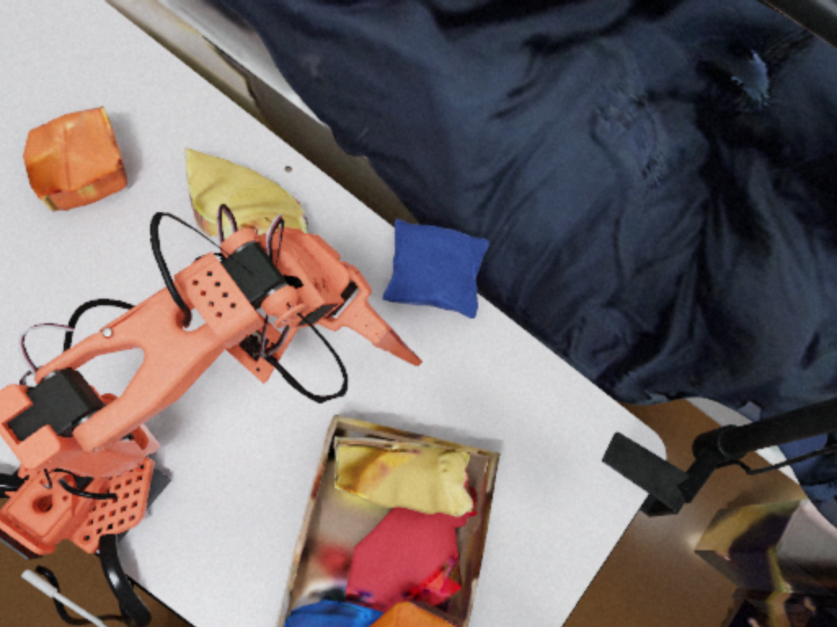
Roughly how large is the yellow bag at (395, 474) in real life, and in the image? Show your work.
Physical size: about 11.6 cm
Edges: (336, 468), (468, 483)
Apparent size = sqrt((468 - 336)^2 + (483 - 468)^2) = 133 px
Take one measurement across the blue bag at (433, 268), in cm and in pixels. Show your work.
Physical size: about 8.2 cm
Edges: (393, 261), (476, 276)
Apparent size = sqrt((476 - 393)^2 + (276 - 261)^2) = 84 px
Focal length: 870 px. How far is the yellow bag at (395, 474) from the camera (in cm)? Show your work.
Depth = focal length * physical size / apparent size = 870 * 11.6 / 133 = 75.9 cm
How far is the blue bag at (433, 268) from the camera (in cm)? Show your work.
Depth = focal length * physical size / apparent size = 870 * 8.2 / 84 = 84.9 cm
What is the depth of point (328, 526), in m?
0.786
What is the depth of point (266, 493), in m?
0.786
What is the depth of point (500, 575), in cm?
81.6
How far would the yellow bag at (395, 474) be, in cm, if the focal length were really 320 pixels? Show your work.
Depth = focal length * physical size / apparent size = 320 * 11.6 / 133 = 27.9 cm
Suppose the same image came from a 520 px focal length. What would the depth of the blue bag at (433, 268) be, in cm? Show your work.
Depth = focal length * physical size / apparent size = 520 * 8.2 / 84 = 50.8 cm
